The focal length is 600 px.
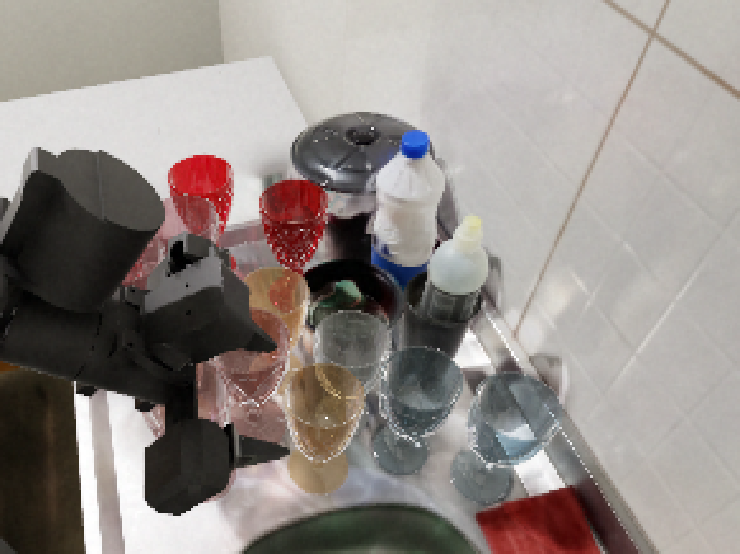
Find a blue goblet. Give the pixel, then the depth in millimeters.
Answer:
(420, 402), 676 millimeters

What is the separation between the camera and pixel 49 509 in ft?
4.87

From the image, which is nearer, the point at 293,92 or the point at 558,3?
the point at 558,3

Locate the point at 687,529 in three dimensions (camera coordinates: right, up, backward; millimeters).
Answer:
(270, -230, -570)

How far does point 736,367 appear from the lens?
50.7cm

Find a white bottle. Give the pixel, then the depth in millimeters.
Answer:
(415, 186), 721 millimeters

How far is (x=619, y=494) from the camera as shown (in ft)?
2.13

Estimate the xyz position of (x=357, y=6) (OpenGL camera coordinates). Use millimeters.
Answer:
(-44, 428, -1087)

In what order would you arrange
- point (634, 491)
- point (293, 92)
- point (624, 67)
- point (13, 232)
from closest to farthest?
point (13, 232)
point (624, 67)
point (634, 491)
point (293, 92)

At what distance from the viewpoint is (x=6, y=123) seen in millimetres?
1378

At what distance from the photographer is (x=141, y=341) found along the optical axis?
326 mm

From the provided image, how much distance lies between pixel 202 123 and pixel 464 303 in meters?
0.99

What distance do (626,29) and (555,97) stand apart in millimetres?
98

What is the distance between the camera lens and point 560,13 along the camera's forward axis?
2.080 feet

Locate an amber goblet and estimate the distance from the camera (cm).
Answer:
(324,410), 65.0 cm

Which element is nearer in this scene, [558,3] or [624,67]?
[624,67]

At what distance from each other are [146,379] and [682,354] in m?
0.44

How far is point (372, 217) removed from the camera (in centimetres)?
81.1

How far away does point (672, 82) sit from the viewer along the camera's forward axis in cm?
53.1

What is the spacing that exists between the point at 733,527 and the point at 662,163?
0.966ft
